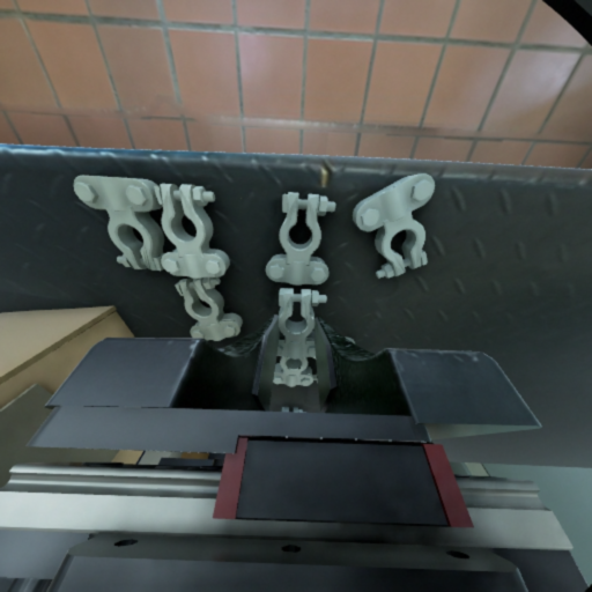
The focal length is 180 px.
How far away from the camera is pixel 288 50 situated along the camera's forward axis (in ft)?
2.41

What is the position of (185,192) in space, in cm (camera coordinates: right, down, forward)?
(-6.9, -6.4, 11.4)

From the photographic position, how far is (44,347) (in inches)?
5.13

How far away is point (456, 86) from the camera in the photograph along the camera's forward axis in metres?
0.78

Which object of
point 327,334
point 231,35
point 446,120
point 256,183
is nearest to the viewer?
point 327,334

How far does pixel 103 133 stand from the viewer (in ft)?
2.88

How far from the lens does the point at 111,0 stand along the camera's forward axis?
26.83 inches

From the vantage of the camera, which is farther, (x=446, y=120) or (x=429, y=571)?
(x=446, y=120)

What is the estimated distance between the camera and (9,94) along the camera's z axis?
0.81 meters

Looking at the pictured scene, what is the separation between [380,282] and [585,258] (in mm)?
155

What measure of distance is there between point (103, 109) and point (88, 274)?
127.3 cm

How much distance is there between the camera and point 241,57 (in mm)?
746

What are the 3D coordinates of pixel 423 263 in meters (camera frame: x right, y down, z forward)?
(0.093, -0.024, 0.134)

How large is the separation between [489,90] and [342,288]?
51.88 inches

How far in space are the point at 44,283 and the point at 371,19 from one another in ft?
4.15

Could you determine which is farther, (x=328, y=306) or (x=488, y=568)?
(x=328, y=306)

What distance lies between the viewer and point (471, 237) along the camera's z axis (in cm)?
13.8
